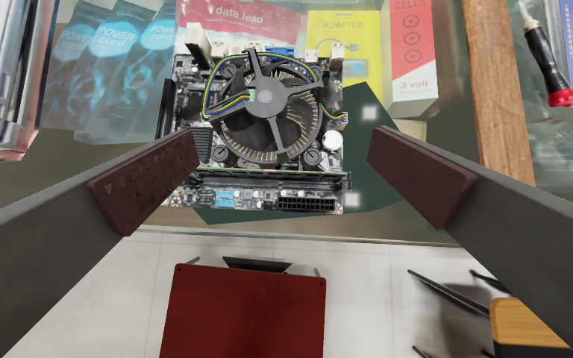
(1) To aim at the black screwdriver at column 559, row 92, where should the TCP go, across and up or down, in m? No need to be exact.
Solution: right 0.27, up 0.02
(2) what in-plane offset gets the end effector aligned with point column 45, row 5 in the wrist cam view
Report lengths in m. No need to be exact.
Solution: left 0.27, up 0.11
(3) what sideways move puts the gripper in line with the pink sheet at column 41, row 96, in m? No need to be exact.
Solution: left 0.26
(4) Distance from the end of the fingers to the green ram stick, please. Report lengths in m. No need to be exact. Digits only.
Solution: 0.06
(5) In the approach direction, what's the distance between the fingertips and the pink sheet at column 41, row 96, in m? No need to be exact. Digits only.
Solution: 0.12
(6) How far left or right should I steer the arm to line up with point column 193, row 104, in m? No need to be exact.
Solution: left 0.09
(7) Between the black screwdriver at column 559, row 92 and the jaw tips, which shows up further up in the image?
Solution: the black screwdriver at column 559, row 92
